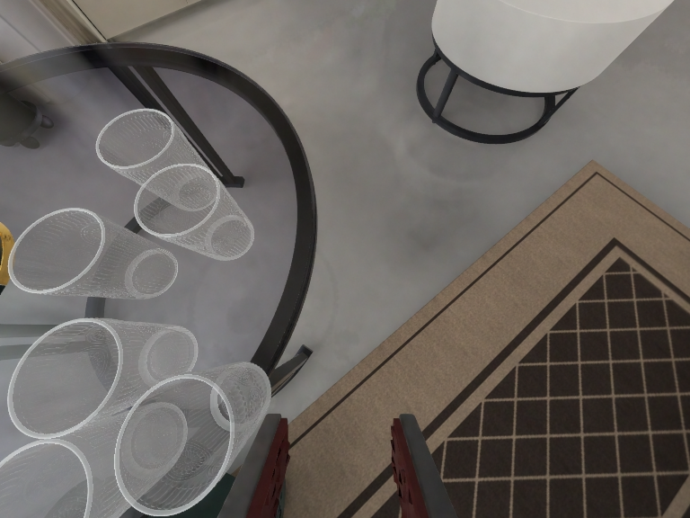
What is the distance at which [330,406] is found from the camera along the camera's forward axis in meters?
0.606

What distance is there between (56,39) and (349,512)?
2.028 m

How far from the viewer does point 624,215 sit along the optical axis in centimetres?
77.6

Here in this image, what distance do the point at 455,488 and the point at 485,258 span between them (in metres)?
0.652

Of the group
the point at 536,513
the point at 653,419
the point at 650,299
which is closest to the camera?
the point at 536,513

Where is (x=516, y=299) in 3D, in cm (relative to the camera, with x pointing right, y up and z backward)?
(55.5, -13.2, -68.9)

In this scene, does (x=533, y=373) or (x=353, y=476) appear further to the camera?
(x=533, y=373)

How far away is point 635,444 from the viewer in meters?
0.573

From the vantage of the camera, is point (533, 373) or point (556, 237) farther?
point (556, 237)

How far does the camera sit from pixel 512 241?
29.50 inches

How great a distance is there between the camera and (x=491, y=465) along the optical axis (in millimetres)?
563

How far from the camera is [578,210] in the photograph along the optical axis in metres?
0.783

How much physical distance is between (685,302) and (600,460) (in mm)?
584

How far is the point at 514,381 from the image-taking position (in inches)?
24.42

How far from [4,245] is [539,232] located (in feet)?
4.064

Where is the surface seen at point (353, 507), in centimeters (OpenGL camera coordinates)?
(2.2, -63.0, -54.0)

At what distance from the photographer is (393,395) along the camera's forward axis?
61.3 centimetres
